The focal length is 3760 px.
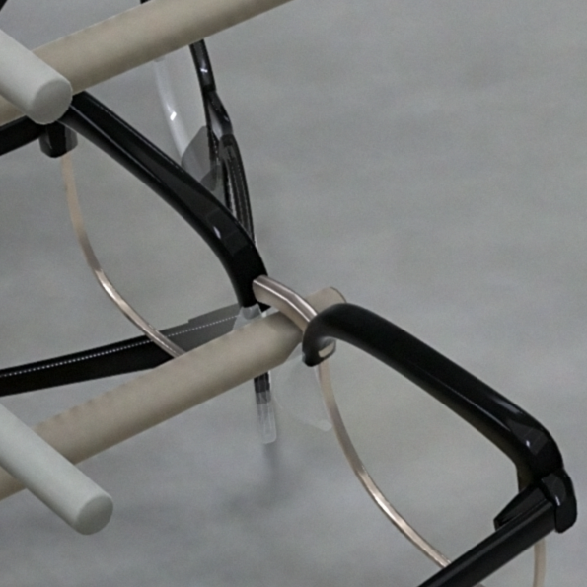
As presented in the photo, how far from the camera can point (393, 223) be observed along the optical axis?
2.390 feet

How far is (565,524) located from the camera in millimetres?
525

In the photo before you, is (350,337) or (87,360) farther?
(87,360)

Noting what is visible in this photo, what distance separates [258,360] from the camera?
571mm

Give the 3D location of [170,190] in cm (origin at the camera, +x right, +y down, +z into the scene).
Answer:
(-1.9, -1.6, 58.3)

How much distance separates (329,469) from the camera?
669 mm

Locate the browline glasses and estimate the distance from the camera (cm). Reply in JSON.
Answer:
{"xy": [434, 428], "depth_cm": 55.2}

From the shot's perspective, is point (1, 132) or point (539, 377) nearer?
point (1, 132)

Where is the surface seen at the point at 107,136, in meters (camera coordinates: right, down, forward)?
(-0.029, -0.025, 0.594)

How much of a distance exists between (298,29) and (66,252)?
0.088 meters

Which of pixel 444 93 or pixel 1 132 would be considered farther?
pixel 444 93

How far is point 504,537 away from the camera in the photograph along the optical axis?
1.704 feet

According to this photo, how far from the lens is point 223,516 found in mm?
660

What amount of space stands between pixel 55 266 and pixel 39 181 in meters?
0.030

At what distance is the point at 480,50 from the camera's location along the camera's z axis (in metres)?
0.776

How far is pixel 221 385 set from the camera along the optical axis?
56.8cm

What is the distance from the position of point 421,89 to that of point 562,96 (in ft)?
0.095

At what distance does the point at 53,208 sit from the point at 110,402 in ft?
0.607
